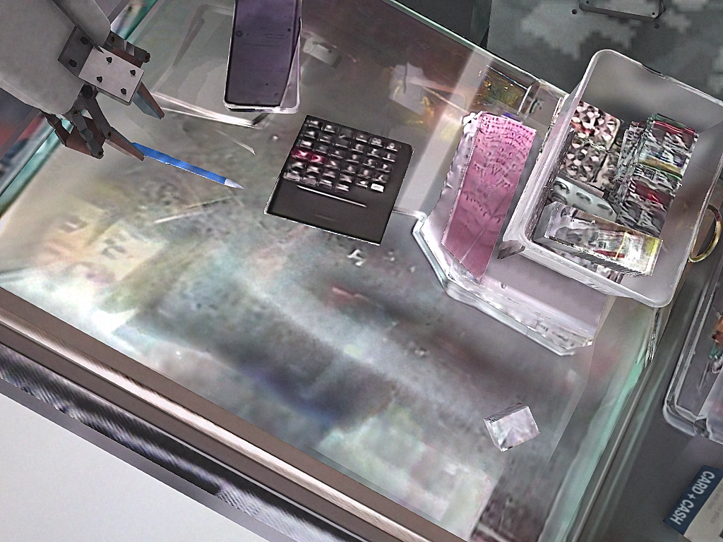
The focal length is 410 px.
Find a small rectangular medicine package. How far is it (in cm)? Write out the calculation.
Pixel: (583, 234)
Edge pixels: (554, 219), (630, 247)
Size in the image = sqrt((630 - 554)**2 + (247 - 219)**2) = 81 px
True size ~ 7.8 cm
Depth = focal length * true size / size in the image = 410 * 7.8 / 81 = 39.5 cm
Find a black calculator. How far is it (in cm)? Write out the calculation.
Pixel: (352, 167)
Edge pixels: (284, 163), (397, 196)
Size in the image = sqrt((397 - 284)**2 + (196 - 163)**2) = 118 px
True size ~ 13.6 cm
Depth = focal length * true size / size in the image = 410 * 13.6 / 118 = 47.3 cm
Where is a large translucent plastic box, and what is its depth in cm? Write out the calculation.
Pixel: (601, 88)
Edge pixels: (580, 281), (674, 79)
Size in the image = sqrt((674 - 580)**2 + (281 - 79)**2) = 223 px
True size ~ 23.0 cm
Depth = focal length * true size / size in the image = 410 * 23.0 / 223 = 42.3 cm
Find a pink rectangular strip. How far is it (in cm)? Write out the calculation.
Pixel: (491, 158)
Edge pixels: (459, 261), (511, 120)
Size in the image = sqrt((511 - 459)**2 + (261 - 120)**2) = 150 px
True size ~ 18.4 cm
Depth = focal length * true size / size in the image = 410 * 18.4 / 150 = 50.3 cm
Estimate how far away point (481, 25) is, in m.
0.97
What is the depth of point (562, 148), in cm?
43.0
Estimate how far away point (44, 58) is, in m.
0.26
